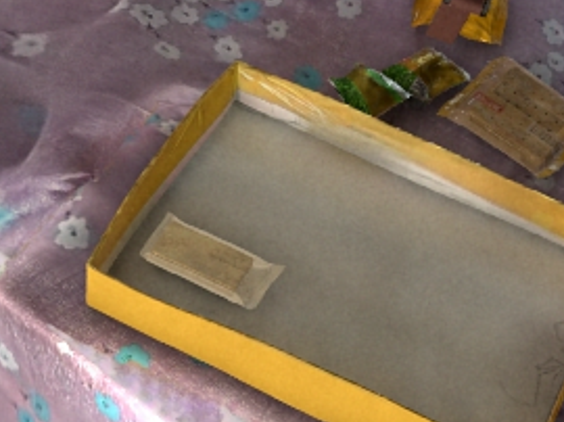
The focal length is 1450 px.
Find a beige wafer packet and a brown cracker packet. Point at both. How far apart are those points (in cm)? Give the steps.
Beige wafer packet: at (184, 253), depth ~ 98.9 cm
Brown cracker packet: at (560, 126), depth ~ 111.3 cm
Difference in the image plane ~ 29.4 cm
Depth difference = 111.3 - 98.9 = 12.4 cm
Distance = sqrt(difference in the image plane**2 + depth difference**2) = sqrt(29.4**2 + 12.4**2) = 31.9 cm
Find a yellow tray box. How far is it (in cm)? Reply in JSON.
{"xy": [468, 358], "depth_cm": 99.5}
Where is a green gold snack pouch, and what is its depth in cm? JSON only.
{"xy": [435, 67], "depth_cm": 111.8}
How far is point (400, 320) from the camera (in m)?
1.00
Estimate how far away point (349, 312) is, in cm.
100.0
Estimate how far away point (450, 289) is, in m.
1.03
